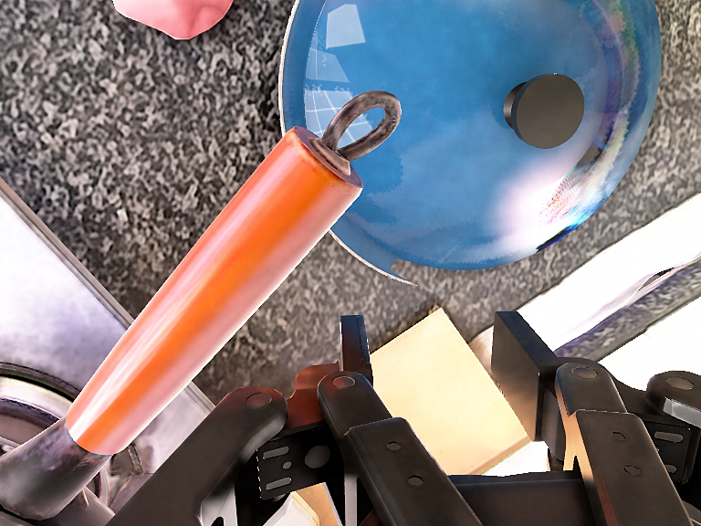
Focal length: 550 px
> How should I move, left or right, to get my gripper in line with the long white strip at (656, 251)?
Right
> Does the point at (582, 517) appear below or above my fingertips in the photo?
Below
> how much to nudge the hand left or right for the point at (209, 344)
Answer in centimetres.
Left by 7.4 cm
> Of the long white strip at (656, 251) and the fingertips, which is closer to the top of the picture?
The long white strip at (656, 251)
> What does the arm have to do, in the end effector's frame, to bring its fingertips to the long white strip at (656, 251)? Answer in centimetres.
Right by 25.1 cm / down by 6.1 cm / forward by 28.6 cm
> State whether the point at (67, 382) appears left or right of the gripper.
Left
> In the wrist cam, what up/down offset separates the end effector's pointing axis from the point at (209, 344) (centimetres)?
Down by 1.3 cm
